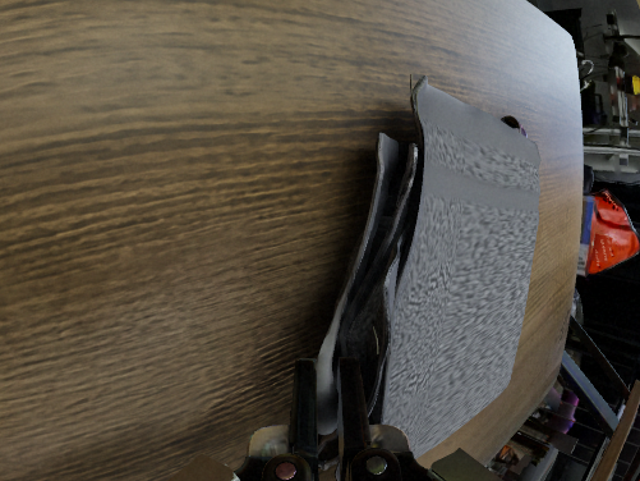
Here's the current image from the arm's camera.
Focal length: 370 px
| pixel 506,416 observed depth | 32 cm |
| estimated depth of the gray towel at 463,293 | 18 cm |
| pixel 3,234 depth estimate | 8 cm |
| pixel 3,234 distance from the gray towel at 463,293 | 19 cm |
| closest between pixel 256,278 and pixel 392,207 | Pixel 256,278 |
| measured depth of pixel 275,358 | 14 cm |
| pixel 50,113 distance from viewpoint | 8 cm |
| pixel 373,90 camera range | 15 cm |
